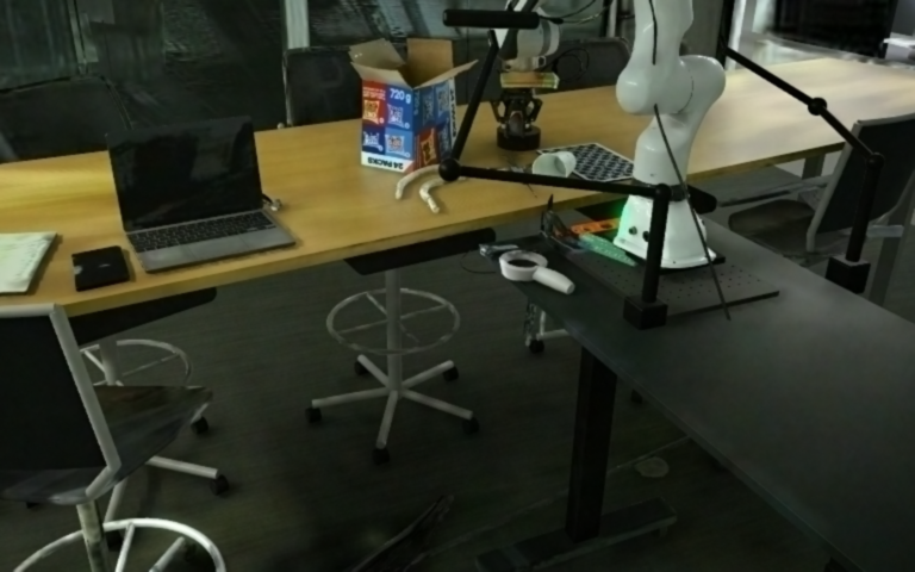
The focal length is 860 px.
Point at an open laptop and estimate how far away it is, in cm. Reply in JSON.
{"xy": [216, 176], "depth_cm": 190.9}
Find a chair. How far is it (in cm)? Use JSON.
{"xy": [399, 389], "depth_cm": 299.5}
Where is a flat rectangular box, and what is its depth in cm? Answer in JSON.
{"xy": [114, 272], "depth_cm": 167.8}
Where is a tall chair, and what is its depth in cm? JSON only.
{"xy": [91, 441], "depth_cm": 143.2}
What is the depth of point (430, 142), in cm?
227.7
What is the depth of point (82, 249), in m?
1.79
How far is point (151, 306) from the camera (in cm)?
224.4
